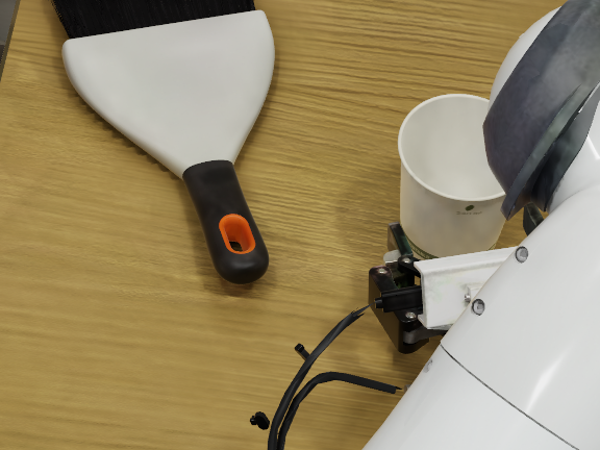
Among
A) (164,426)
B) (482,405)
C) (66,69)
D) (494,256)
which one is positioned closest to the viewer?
(482,405)

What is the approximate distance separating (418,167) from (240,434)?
0.738ft

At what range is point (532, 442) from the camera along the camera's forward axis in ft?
4.430

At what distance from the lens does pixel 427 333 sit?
202.4 cm

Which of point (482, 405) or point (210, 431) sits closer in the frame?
point (482, 405)

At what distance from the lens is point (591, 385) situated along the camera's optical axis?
53.08 inches

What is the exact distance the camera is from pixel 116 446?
205.2cm

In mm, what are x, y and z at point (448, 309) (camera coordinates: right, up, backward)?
(89, -51, -1920)

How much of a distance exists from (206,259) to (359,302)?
106mm

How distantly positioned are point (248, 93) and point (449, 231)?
20.3 cm

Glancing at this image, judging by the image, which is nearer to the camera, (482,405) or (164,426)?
(482,405)

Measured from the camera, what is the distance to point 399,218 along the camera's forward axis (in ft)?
7.169

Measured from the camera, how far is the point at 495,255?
6.320 ft

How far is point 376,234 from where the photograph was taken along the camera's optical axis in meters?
2.175

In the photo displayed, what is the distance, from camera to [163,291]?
6.989 feet

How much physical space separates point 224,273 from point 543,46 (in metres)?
0.691

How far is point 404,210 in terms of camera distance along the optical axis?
83.43 inches

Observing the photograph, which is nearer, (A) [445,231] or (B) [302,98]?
(A) [445,231]

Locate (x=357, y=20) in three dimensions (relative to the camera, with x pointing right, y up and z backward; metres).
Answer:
(0.041, 0.146, -2.292)

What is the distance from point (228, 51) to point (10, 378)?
304 millimetres

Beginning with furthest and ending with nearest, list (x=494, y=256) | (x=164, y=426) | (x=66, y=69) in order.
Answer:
(x=66, y=69)
(x=164, y=426)
(x=494, y=256)

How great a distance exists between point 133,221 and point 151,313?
77 mm

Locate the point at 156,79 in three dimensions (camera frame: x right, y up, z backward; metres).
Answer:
(-0.099, 0.100, -2.217)
